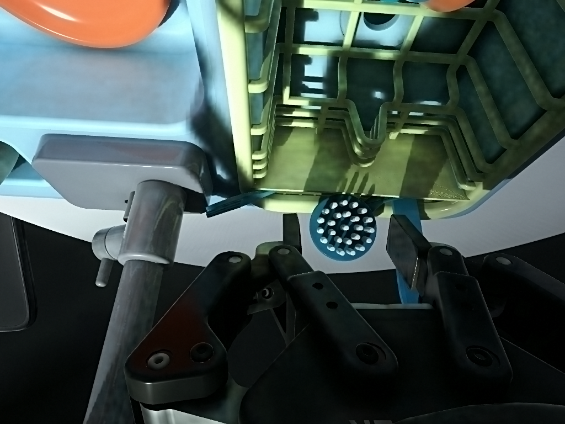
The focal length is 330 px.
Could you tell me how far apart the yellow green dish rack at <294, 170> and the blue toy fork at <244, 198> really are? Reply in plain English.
I'd say 0.035 m.
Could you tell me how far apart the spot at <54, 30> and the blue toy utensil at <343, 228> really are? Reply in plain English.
I'd say 0.179 m.
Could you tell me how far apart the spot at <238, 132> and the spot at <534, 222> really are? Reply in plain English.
I'd say 0.468 m.
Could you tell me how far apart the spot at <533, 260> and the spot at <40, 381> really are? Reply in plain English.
I'd say 1.485 m.
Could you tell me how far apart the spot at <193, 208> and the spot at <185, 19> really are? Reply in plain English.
I'd say 0.100 m.
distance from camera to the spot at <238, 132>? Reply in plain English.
That's 0.146 m.
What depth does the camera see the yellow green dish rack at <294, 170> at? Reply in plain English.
Approximately 0.196 m.
